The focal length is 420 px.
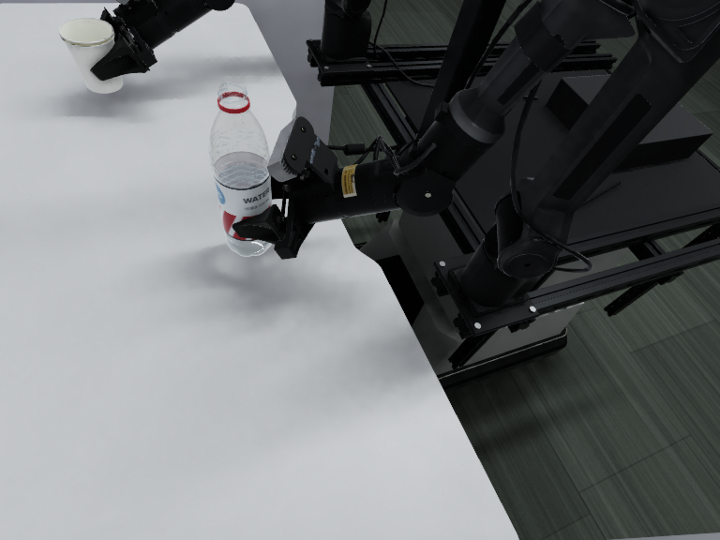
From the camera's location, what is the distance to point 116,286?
0.539 m

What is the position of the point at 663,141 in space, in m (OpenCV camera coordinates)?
(0.614, -0.261, 0.851)

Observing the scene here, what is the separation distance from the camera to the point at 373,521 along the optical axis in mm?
439

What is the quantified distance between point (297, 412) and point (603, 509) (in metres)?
1.179

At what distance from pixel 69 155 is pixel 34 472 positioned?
46.2 cm

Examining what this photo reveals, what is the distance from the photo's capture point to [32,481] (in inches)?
16.08

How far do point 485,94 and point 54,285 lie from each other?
542mm

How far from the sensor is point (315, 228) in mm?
650

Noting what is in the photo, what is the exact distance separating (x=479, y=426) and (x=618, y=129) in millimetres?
1118

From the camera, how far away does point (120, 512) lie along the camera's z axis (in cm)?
40.7

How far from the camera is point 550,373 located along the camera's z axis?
1434mm

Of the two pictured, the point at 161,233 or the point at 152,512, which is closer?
the point at 152,512

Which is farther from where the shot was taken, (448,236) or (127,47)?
(448,236)

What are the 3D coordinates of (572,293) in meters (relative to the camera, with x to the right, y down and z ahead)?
(0.321, 0.036, 0.636)

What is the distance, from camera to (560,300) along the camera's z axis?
0.625 meters

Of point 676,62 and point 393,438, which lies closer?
point 676,62

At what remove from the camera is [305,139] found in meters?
0.433
